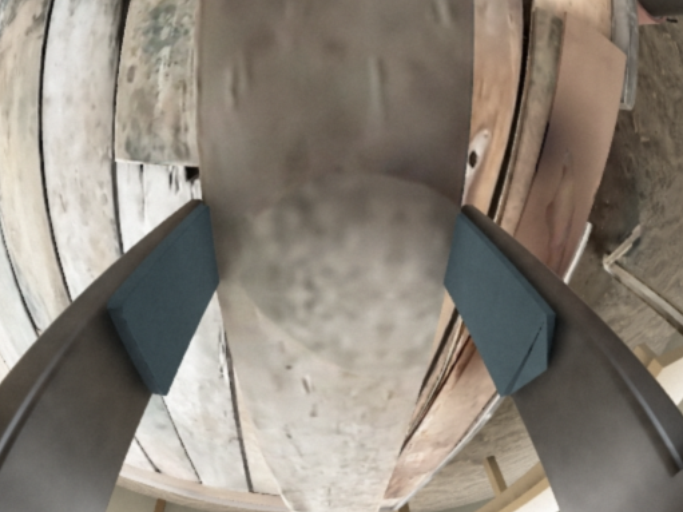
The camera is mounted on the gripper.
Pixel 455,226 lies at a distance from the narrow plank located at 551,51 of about 17 centimetres.
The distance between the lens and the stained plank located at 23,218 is 15 centimetres.
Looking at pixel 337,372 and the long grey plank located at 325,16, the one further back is pixel 337,372.
